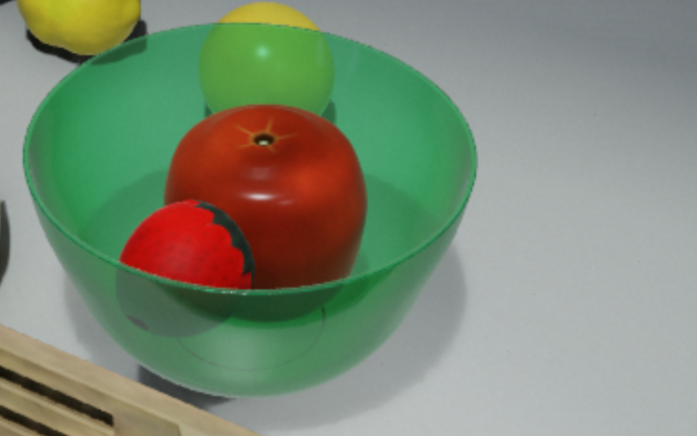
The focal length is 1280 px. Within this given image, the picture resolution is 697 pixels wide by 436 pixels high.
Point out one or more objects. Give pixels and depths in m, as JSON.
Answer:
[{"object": "yellow lemon", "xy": [75, 6], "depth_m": 0.573}]

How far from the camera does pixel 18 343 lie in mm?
388

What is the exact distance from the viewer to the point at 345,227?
44.1cm

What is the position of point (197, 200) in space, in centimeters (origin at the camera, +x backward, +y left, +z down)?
(-41.0, 4.9, -0.6)

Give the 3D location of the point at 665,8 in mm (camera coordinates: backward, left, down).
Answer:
(-677, -163, -108)

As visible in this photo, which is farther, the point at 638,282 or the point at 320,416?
the point at 638,282

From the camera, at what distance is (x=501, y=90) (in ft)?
1.996

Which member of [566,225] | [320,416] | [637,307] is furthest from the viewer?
[566,225]

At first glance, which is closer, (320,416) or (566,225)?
(320,416)

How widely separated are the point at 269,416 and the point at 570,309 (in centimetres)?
12.9

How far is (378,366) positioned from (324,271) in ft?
0.149

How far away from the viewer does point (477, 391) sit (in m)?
0.461

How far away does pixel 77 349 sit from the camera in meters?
0.460

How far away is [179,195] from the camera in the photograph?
1.429 ft

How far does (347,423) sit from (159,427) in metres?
0.090

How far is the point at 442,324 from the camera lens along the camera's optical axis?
1.593 feet

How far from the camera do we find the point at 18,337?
389 mm
